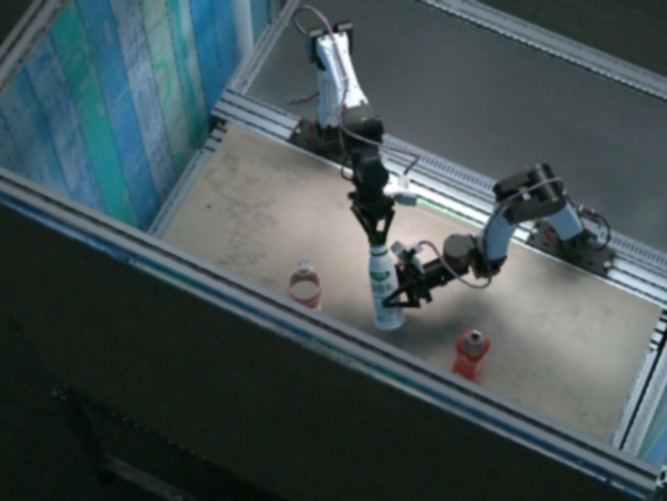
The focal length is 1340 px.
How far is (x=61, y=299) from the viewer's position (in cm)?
231.9

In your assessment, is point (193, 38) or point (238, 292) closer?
point (238, 292)

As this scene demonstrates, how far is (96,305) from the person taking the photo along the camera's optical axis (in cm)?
224.6

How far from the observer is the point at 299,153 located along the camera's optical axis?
3.176m

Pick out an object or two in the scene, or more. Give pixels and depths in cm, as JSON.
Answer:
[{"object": "white bottle", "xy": [382, 283], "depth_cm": 283.4}, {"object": "red bottle", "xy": [474, 355], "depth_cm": 276.8}]

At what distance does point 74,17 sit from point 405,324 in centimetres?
104.8

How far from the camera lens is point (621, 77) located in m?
3.272

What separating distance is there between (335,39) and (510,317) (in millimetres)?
739

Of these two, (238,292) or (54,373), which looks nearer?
(238,292)

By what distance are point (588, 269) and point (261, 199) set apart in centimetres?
76.8

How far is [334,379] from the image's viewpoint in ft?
6.537

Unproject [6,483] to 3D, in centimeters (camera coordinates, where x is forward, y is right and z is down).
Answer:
(363.4, -88.3, 62.8)

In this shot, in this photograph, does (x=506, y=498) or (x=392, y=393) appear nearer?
(x=392, y=393)

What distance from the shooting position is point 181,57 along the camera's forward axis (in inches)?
114.15

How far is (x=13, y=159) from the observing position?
2369 mm

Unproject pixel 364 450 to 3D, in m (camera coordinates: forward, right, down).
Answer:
(2.232, 0.052, 0.332)

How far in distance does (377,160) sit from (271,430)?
58.7 centimetres

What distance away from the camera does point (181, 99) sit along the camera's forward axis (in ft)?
9.863
